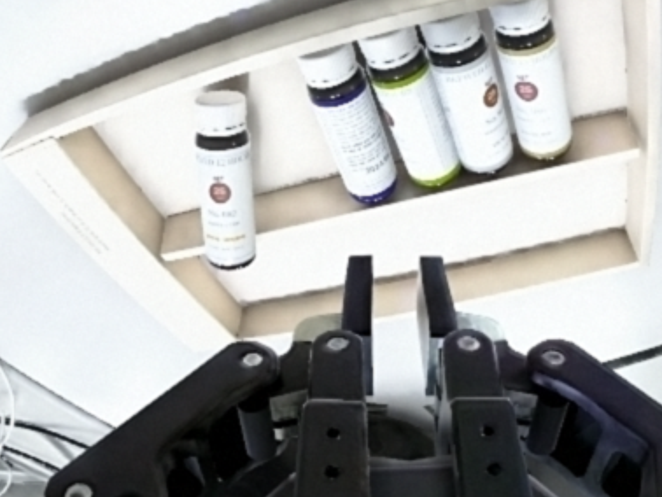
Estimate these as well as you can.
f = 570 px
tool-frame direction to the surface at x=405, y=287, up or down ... down
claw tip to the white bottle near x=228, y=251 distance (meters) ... 0.105
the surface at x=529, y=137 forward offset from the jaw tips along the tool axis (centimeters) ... 7.6
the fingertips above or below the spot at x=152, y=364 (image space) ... above
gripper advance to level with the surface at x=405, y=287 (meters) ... 0.134
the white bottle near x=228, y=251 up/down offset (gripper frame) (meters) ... down: 0.031
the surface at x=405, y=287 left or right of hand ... right
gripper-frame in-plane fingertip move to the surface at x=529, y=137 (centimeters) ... right: 5.8, up: 2.0
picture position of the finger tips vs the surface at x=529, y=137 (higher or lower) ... lower
